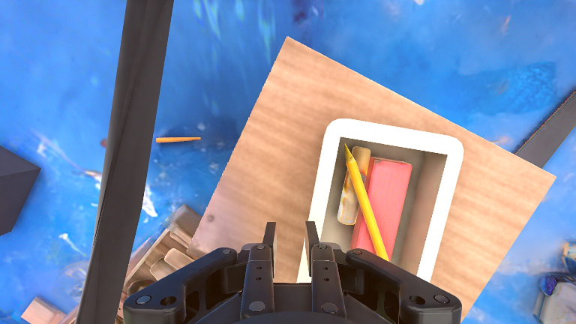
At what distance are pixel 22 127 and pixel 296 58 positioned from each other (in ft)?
1.632

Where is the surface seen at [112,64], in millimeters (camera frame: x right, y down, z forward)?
(-282, -157, 446)

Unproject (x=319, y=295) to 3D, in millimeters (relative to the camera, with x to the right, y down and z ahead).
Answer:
(12, 51, 106)

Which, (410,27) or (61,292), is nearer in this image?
(410,27)

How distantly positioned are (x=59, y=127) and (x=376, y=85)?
50.6 cm

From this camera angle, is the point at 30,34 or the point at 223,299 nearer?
the point at 223,299

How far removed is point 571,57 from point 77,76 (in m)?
0.792

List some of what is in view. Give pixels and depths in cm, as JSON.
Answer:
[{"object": "red box", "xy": [386, 200], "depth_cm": 24.4}, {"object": "yellow pencil", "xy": [364, 201], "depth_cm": 23.7}]

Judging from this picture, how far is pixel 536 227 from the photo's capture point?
1.597 feet

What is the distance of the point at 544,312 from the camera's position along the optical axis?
0.505 m

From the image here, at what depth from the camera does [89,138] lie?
1.523ft

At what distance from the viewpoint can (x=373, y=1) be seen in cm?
43.1

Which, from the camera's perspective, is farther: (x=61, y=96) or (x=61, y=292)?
(x=61, y=292)

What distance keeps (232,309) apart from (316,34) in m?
0.425

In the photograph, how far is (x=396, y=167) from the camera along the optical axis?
239 mm

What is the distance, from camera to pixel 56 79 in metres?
0.449

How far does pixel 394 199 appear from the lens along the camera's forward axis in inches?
9.59

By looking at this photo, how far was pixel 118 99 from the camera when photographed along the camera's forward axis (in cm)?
3.7
